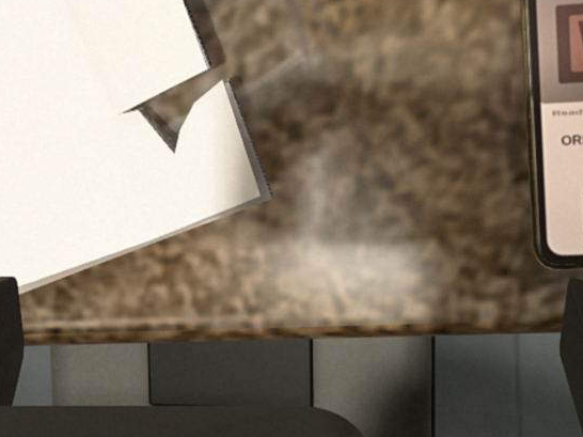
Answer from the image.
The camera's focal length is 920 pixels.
Prompt: Tell me how far into the scene pixel (x=40, y=433) sits, measured from the camera.
Options: 128 millimeters | 68 millimeters
Response: 68 millimeters

Prompt: Is pixel (x=5, y=0) nearer the camera than pixel (x=312, y=388), or is it the reverse?
Options: pixel (x=5, y=0) | pixel (x=312, y=388)
Response: pixel (x=5, y=0)

Prompt: Between pixel (x=221, y=379) and pixel (x=92, y=107), which is further from where the shot was taken?
Options: pixel (x=221, y=379) | pixel (x=92, y=107)
Response: pixel (x=221, y=379)

Prompt: distance camera pixel (x=187, y=168)
Options: 193 millimeters | 373 millimeters | 1389 millimeters | 720 millimeters
Response: 373 millimeters

